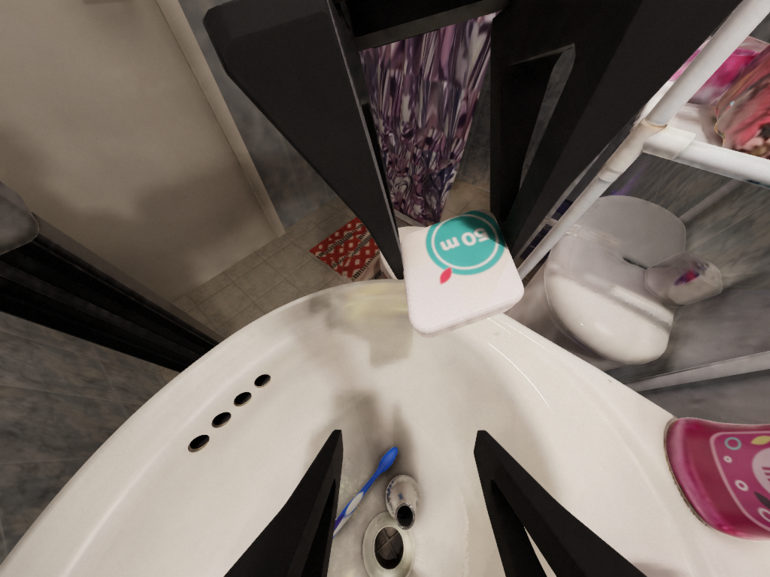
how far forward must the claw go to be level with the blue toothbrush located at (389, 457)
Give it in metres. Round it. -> 0.13 metres
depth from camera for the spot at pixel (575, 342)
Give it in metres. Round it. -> 0.39 metres
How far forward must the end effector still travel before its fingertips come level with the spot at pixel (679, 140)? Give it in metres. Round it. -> 0.15 metres
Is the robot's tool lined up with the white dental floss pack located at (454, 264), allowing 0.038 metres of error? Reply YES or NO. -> NO
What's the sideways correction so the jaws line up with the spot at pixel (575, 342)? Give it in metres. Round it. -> right: 0.31 metres
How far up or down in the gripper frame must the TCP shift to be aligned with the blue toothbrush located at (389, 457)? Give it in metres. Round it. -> down: 0.21 metres
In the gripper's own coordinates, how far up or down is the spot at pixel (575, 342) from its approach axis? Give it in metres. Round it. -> down: 0.13 metres
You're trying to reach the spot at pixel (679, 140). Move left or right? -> right
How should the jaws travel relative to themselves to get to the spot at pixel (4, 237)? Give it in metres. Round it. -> left: 0.34 metres, up: 0.06 metres, forward: 0.14 metres
